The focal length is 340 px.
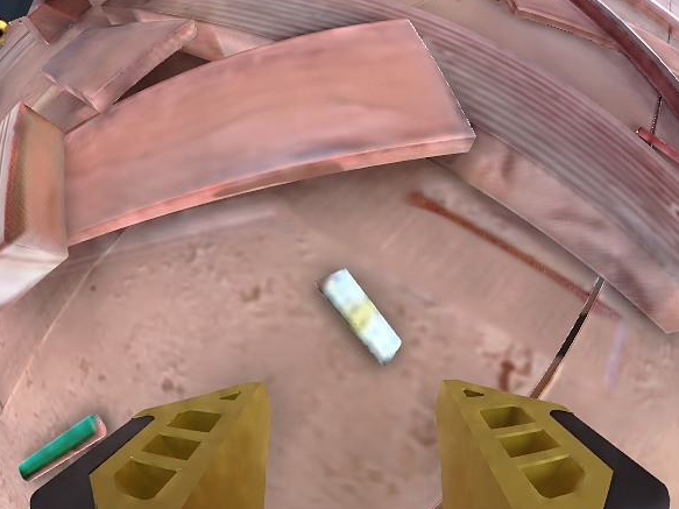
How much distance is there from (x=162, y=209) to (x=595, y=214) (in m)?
0.168

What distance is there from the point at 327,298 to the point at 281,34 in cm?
12.5

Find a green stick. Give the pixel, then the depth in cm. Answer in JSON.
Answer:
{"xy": [37, 462], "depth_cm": 10.3}

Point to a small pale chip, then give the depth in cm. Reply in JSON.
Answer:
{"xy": [341, 281], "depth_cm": 13.0}

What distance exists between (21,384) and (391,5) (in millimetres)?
299

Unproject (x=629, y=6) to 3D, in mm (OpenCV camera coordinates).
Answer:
(359, -318, 223)

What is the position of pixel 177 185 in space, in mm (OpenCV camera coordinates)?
(-59, -25, 111)

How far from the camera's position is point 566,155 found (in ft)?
0.355

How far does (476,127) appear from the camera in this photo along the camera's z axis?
0.114m

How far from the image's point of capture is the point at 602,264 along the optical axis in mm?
122

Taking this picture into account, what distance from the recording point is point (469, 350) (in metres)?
0.125

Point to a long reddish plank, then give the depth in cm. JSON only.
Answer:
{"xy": [284, 136], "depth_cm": 10.9}

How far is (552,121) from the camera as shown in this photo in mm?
114

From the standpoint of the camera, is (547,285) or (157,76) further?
(157,76)

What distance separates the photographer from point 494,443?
0.051 m

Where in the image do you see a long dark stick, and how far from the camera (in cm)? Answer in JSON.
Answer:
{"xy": [676, 87], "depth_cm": 14.5}

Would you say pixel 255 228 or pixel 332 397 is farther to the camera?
pixel 255 228

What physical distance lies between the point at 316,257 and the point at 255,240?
2.8cm

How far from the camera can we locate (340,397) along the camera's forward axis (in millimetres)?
122

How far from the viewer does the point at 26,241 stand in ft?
0.292
